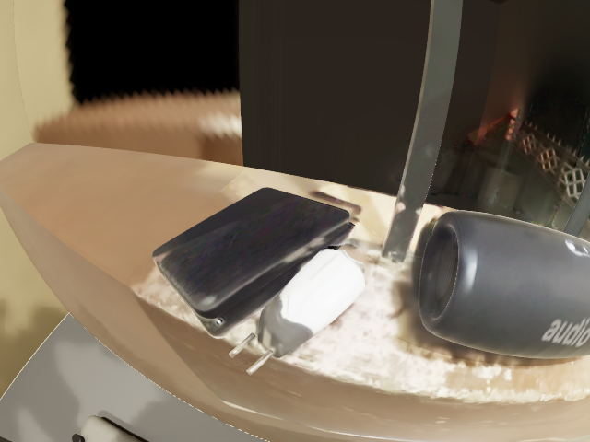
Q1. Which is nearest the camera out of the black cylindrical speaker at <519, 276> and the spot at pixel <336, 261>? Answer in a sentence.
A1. It's the black cylindrical speaker at <519, 276>.

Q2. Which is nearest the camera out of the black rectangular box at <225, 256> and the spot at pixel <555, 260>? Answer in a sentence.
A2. It's the spot at pixel <555, 260>.

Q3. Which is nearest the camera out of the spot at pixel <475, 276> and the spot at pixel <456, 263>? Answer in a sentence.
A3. It's the spot at pixel <475, 276>.

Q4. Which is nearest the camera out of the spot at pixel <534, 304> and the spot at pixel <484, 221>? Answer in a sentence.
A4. It's the spot at pixel <534, 304>.

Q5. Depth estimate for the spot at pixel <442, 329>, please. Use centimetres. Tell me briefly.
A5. Estimated at 13.0cm.

